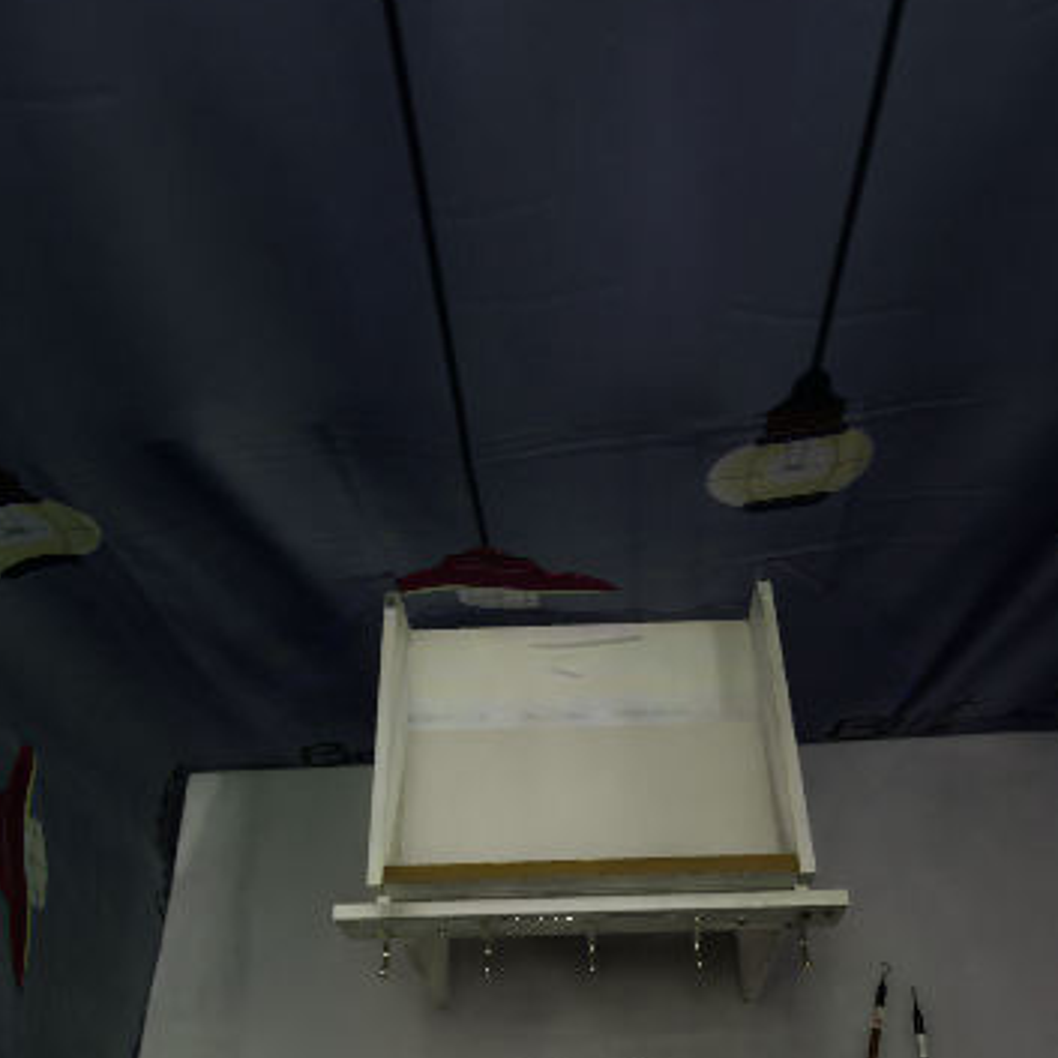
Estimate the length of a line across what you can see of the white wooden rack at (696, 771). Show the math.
Physical size ≈ 32.5 cm
Edge pixels: (371, 802), (803, 791)
Size in the image = √((803 − 371)² + (802 − 791)²) = 432 px
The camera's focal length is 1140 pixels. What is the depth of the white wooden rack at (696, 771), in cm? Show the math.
Depth = focal length × physical size / size in the image = 1140 × 32.5 / 432 = 85.8 cm
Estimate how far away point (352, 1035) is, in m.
1.176
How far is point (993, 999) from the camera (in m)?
1.143
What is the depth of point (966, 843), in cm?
122.7
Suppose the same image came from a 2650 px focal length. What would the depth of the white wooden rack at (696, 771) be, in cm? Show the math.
Depth = focal length × physical size / size in the image = 2650 × 32.5 / 432 = 199.4 cm
